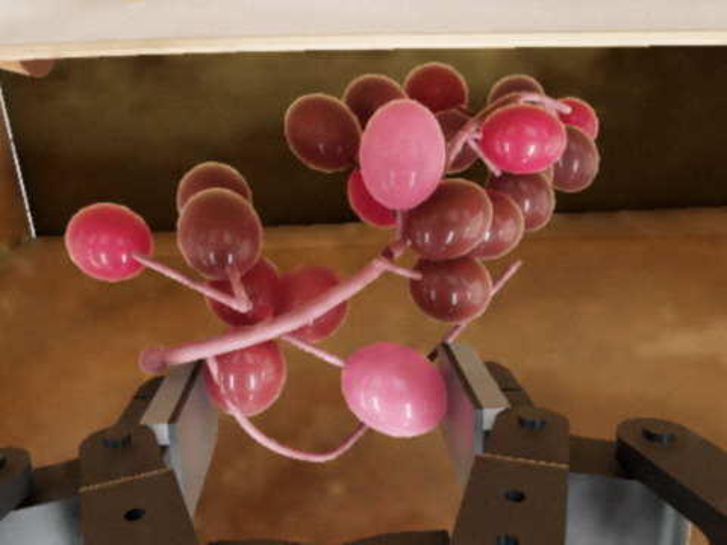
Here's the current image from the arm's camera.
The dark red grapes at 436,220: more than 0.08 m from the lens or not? yep
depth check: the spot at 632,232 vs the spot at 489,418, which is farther the spot at 632,232
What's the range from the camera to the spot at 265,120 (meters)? 0.334 m
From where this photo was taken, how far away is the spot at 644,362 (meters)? 0.222 m
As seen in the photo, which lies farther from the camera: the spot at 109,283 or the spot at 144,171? the spot at 144,171
